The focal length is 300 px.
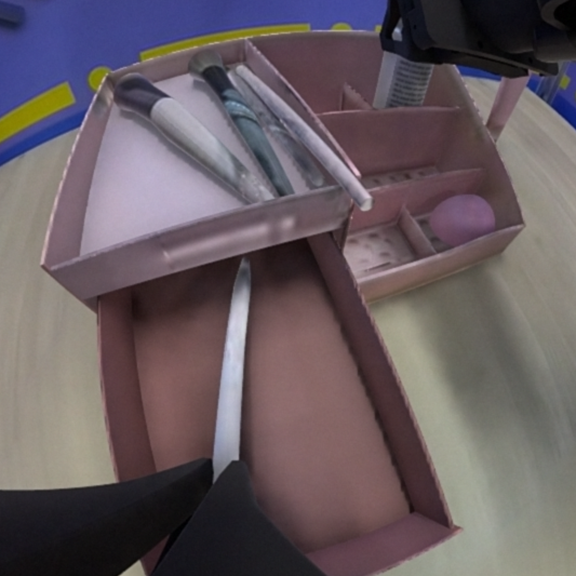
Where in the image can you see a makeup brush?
(157, 105)

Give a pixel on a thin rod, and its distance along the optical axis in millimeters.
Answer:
[309, 134], 93 millimeters

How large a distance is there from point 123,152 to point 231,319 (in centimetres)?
9.9

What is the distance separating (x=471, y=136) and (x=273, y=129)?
0.176 meters

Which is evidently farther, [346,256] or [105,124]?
[346,256]

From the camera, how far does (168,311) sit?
4.85 inches

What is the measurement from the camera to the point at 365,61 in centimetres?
19.1

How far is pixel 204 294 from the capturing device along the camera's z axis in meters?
0.127

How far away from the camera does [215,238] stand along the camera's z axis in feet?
0.285

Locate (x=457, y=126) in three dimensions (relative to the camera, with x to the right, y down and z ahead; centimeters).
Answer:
(14.3, -13.1, 19.8)

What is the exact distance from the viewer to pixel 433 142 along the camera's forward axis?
0.708ft

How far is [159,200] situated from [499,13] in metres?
0.162

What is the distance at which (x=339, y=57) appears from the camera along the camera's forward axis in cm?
18.4

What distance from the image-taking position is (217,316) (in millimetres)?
122

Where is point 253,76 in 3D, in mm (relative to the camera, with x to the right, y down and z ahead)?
(-19, -115, 136)

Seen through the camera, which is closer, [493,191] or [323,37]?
[323,37]

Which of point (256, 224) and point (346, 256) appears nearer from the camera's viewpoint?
point (256, 224)

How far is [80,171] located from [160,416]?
0.352 ft

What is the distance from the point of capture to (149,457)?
0.301 ft
